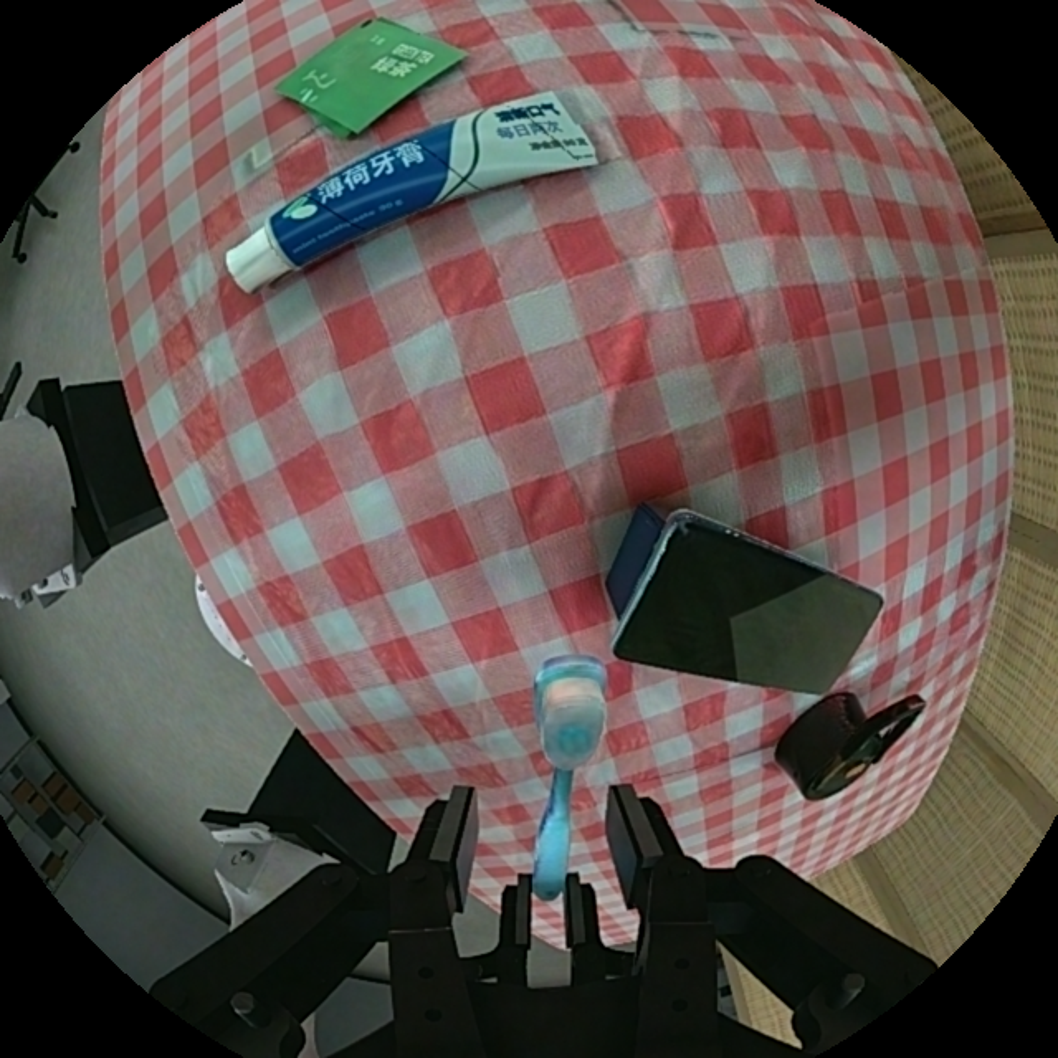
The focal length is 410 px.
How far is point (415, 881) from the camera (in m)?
0.063
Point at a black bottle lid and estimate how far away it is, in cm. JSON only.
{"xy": [837, 734], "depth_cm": 23.3}
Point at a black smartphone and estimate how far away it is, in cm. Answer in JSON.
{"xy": [771, 640], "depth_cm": 18.2}
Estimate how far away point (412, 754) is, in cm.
27.5
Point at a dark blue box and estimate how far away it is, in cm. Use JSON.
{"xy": [629, 574], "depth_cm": 19.5}
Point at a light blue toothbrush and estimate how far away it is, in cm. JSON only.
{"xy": [561, 695], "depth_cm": 7.6}
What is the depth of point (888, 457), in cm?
20.2
